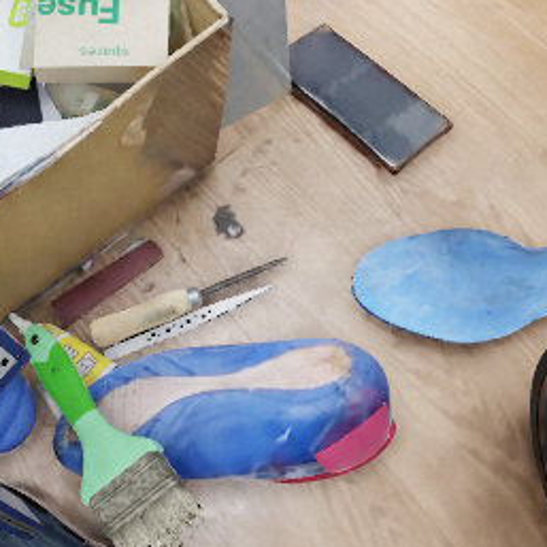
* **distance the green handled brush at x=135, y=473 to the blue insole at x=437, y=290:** 258 millimetres
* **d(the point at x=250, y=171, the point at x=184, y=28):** 166 millimetres
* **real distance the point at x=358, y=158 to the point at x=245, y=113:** 110 millimetres
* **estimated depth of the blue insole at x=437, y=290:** 483 millimetres
